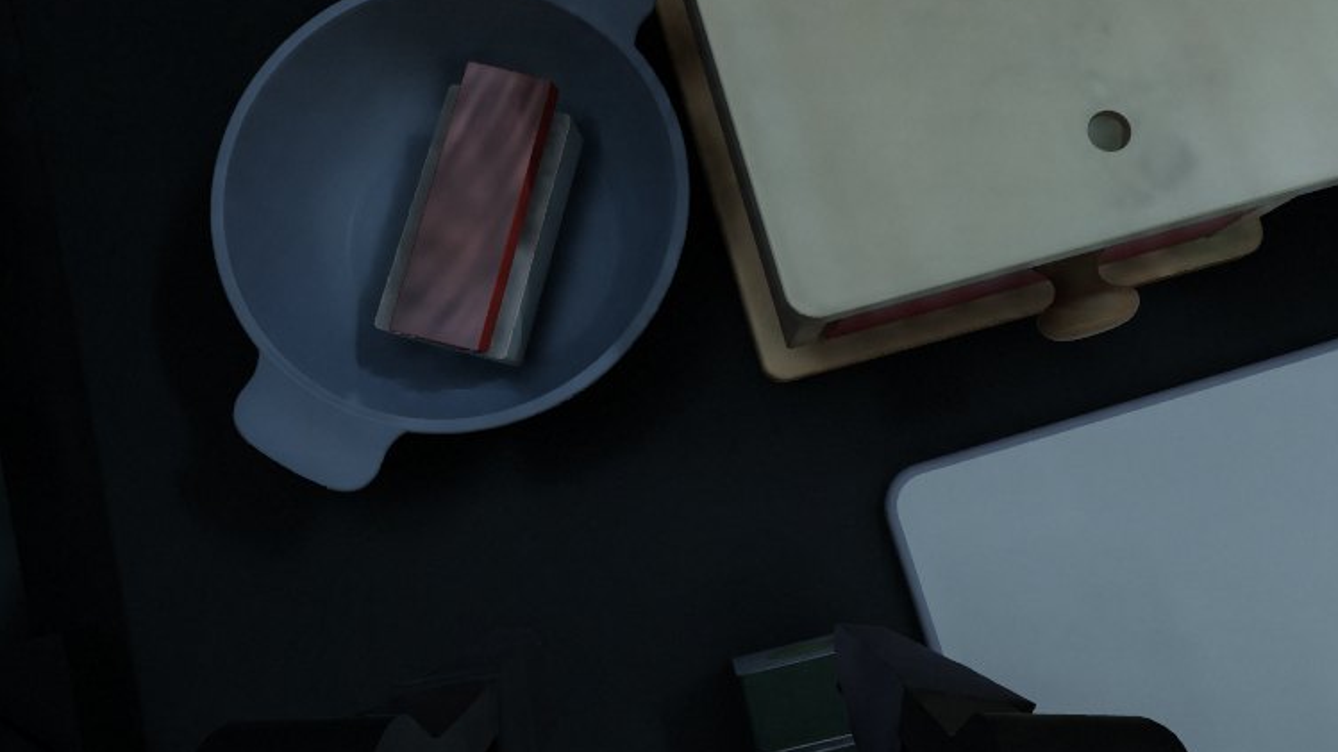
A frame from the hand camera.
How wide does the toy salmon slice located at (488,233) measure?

2.6cm

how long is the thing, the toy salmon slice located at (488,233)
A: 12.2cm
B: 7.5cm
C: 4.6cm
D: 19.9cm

B

